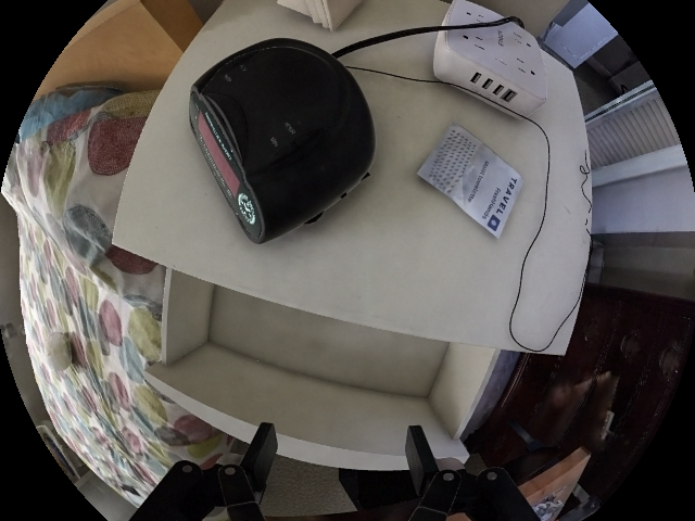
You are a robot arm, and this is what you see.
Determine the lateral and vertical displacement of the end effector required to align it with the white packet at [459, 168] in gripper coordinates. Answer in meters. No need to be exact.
Right 0.08 meters / up 0.16 meters
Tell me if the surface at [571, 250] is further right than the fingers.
Yep
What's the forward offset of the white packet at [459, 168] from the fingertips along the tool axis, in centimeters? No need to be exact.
About 4 centimeters
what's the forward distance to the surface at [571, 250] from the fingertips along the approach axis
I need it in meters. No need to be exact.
About 0.04 meters
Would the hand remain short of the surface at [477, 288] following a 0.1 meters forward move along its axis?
Nope
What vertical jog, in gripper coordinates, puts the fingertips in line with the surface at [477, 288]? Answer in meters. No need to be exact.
Up 0.08 meters
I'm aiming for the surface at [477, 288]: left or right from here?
Right
